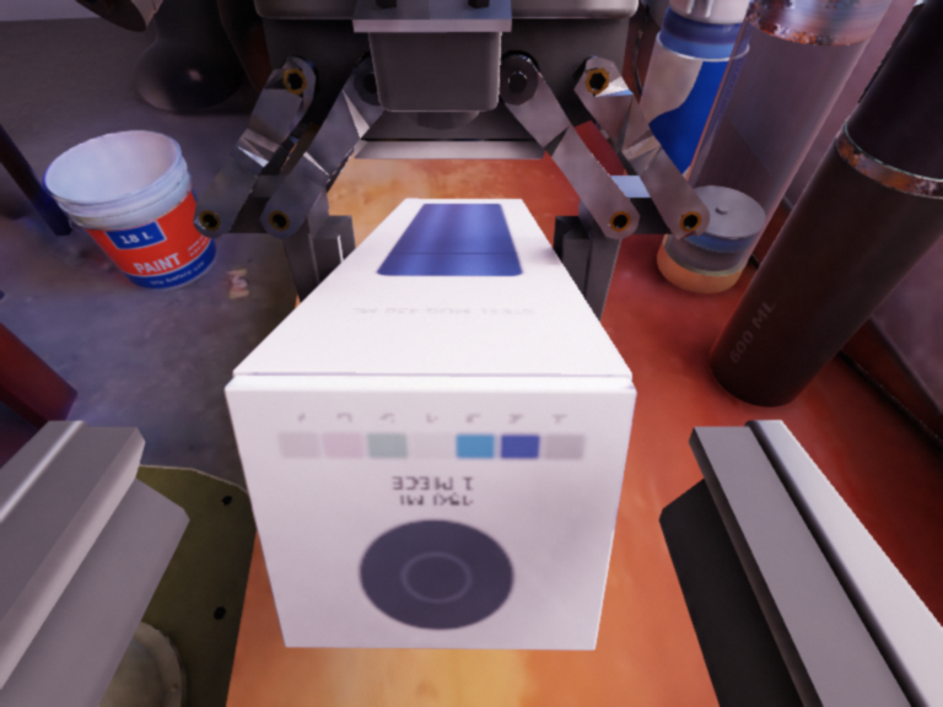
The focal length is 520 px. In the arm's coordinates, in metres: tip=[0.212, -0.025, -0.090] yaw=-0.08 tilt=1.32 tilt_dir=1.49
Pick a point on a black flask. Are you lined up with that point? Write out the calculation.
Black flask: at (829, 282)
Where the gripper would land if it went straight down: (429, 442)
Error right in the image ≈ 0.195 m
Error up in the image ≈ 0.150 m
Image right, in the arm's axes = (cos(yaw), sin(yaw)) = (cos(-0.08), sin(-0.08)) = (0.997, -0.080)
Image up, in the arm's axes = (-sin(yaw), cos(yaw)) = (0.080, 0.997)
Move = error right × image right + error up × image up = 0.195 × (0.997, -0.080) + 0.150 × (0.080, 0.997) = (0.206, 0.134) m
New position = tip + move = (0.212, -0.025) + (0.206, 0.134) = (0.418, 0.109) m
Length of the move = √(0.206² + 0.134²) = 0.246 m
Lined up (within 0.02 m)? 0.246 ≥ 0.02, so no
